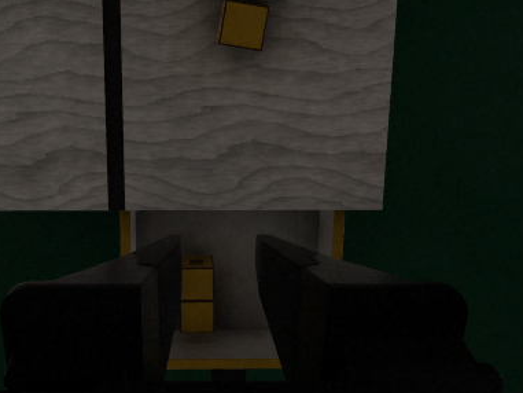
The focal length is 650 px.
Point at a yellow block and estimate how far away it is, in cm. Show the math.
Location: (194, 322)
Edge pixels: (179, 316), (214, 316)
Size in pixels = 214 − 179 = 35 px
True size ≈ 1.4 cm
Distance from the camera = focal length × true size / size in pixels = 650 × 1.4 / 35 = 26.0 cm
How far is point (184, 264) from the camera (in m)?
0.264
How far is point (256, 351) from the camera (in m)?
0.264
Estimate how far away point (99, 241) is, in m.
0.331
